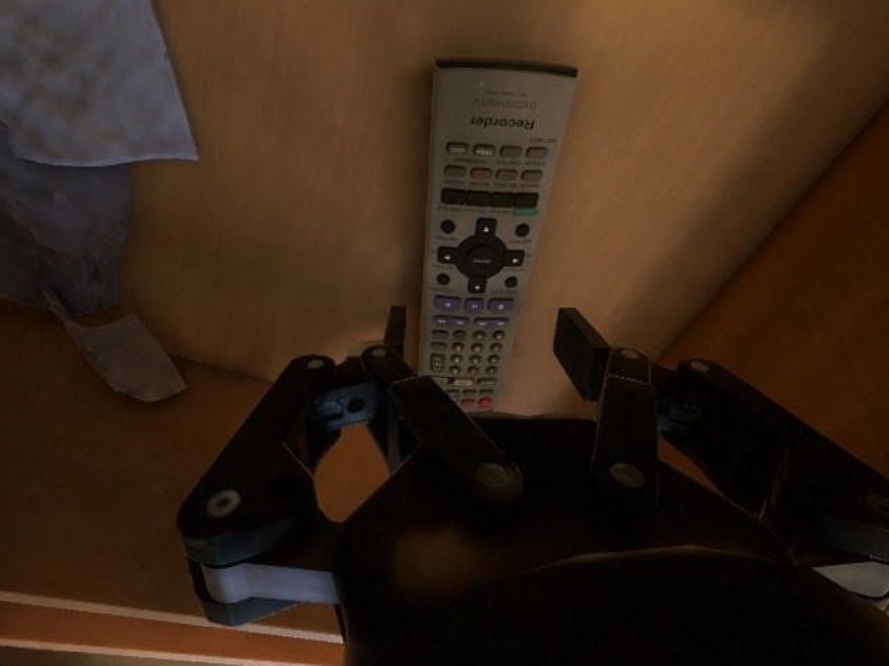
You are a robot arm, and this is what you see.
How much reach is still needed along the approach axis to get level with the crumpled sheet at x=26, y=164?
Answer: 1.6 centimetres in the pointing direction.
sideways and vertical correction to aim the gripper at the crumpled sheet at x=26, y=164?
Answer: Just 18.5 centimetres left and 6.5 centimetres up.
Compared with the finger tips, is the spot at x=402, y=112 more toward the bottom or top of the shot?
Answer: The spot at x=402, y=112 is nearer the top of the shot than the finger tips.
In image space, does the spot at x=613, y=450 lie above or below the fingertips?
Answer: In the photo, the spot at x=613, y=450 is below the fingertips.
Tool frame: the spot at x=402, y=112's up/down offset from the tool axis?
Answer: 8.5 centimetres up.
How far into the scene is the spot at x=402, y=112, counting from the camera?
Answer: Approximately 17.3 centimetres.
